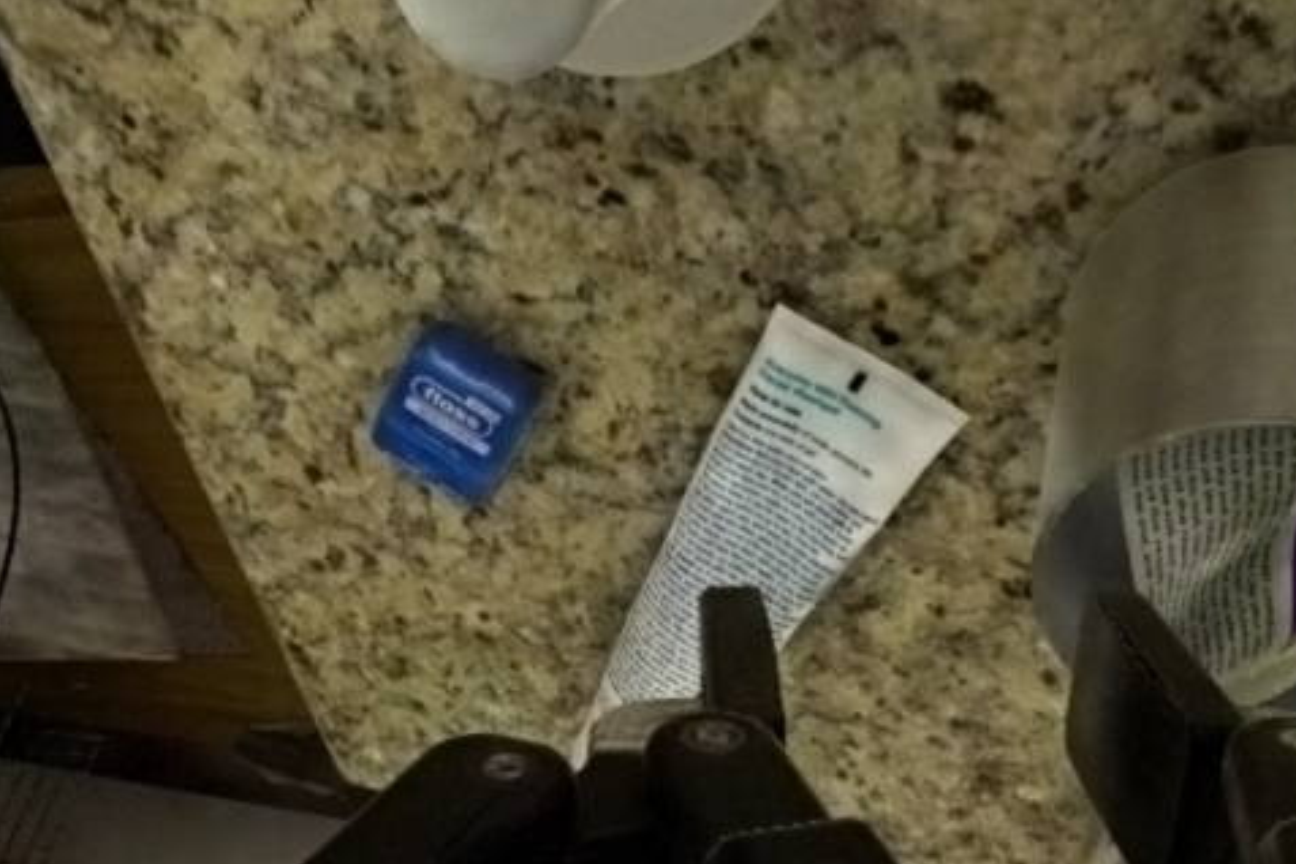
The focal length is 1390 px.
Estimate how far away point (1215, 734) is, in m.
0.134
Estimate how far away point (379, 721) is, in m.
0.568
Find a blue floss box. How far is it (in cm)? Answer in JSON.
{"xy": [438, 436], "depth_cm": 41.9}
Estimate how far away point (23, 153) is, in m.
0.570
